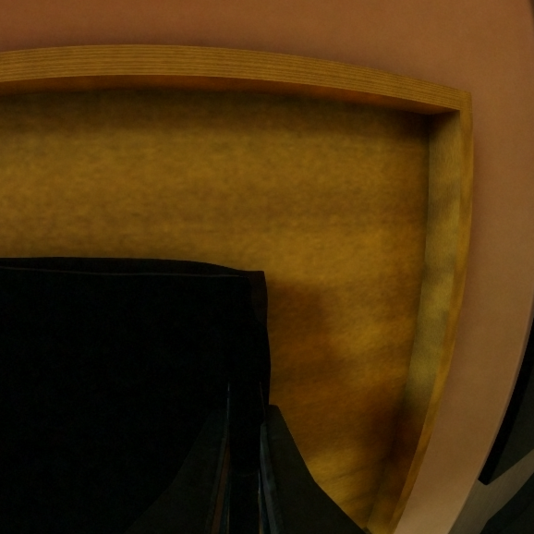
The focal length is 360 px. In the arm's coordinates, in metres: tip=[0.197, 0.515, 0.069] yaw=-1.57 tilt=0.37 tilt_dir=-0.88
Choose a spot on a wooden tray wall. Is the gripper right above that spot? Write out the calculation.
Wooden tray wall: at (442, 228)
Spot straight below the gripper: (223, 373)
Error right in the picture ≈ 0.085 m
Error up in the picture ≈ 0.048 m
Picture right, in the arm's axes = (cos(yaw), sin(yaw)) = (cos(-1.57), sin(-1.57)) = (0.001, -1.000)
Picture up, in the arm's axes = (-sin(yaw), cos(yaw)) = (1.000, 0.001)
Move = error right × picture right + error up × picture up = 0.085 × (0.001, -1.000) + 0.048 × (1.000, 0.001) = (0.048, -0.085) m
Target = tip + move = (0.197, 0.515) + (0.048, -0.085) = (0.245, 0.430) m
Distance to move = √(0.048² + (-0.085)²) = 0.098 m
Lined up (within 0.02 m)? 0.098 ≥ 0.02, so no
